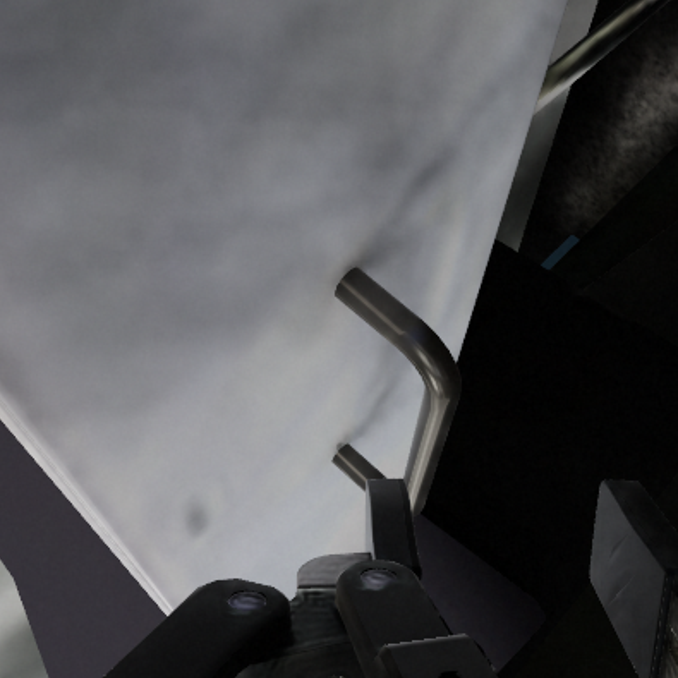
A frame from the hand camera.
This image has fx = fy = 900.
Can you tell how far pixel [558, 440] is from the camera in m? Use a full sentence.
Pixel [558, 440] has a depth from the camera of 0.589 meters.
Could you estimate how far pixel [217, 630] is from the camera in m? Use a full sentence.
Pixel [217, 630] lies at roughly 0.109 meters from the camera.
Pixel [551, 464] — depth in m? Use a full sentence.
Along the camera's viewing axis, pixel [551, 464] is 0.583 meters out.
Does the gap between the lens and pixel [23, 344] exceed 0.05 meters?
yep
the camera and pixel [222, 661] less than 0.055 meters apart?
nope
